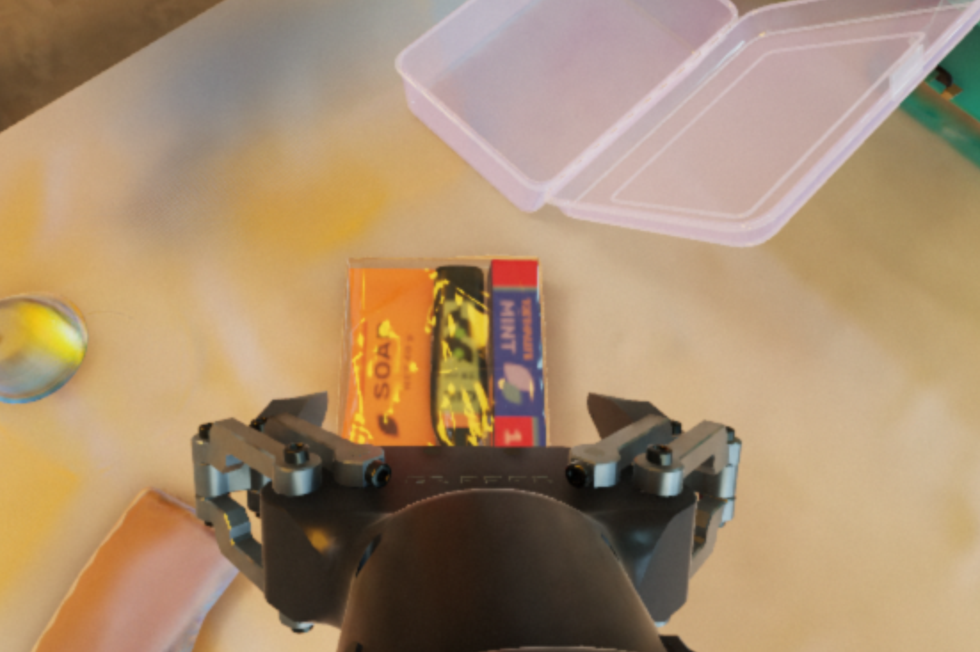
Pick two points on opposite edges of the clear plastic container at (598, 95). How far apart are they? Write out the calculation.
Real span ≈ 21.5 cm
Edges: (407, 46), (896, 107)
Span in the image = √((896 − 407)² + (107 − 46)²) = 493 px
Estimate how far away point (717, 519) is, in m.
0.150
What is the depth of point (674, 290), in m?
0.292
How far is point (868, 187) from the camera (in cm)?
31.1
